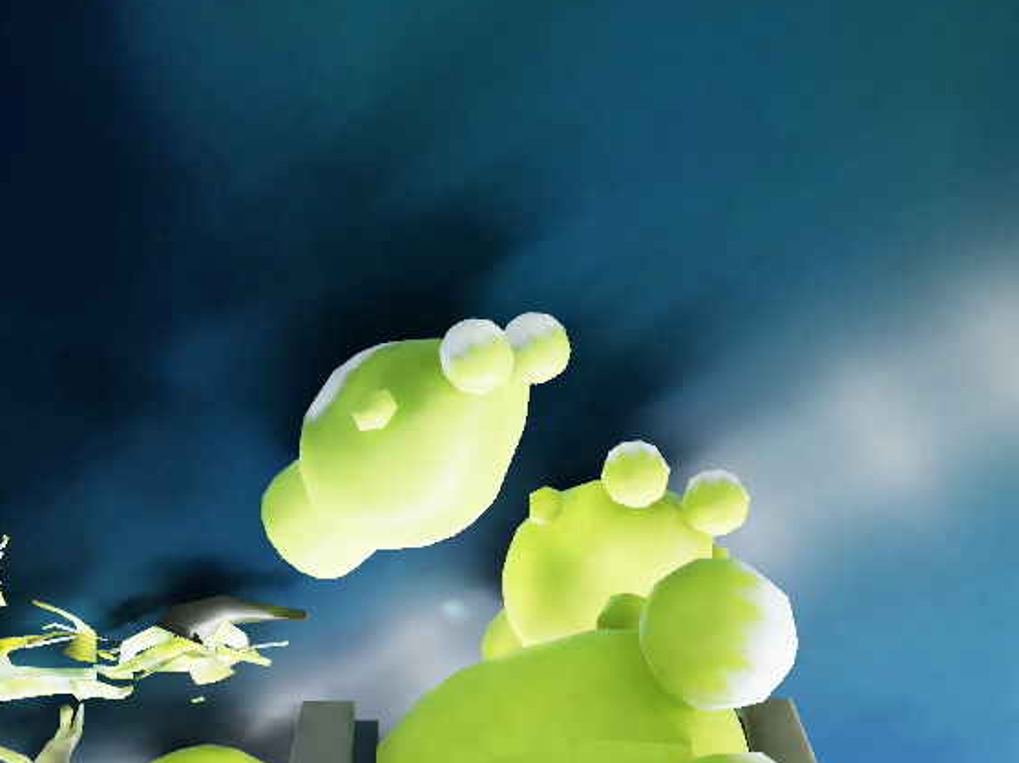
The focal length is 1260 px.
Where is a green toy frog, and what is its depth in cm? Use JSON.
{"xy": [393, 462], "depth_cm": 18.3}
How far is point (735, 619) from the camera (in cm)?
8.3
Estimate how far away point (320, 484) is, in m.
0.19
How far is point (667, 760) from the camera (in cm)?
8.4
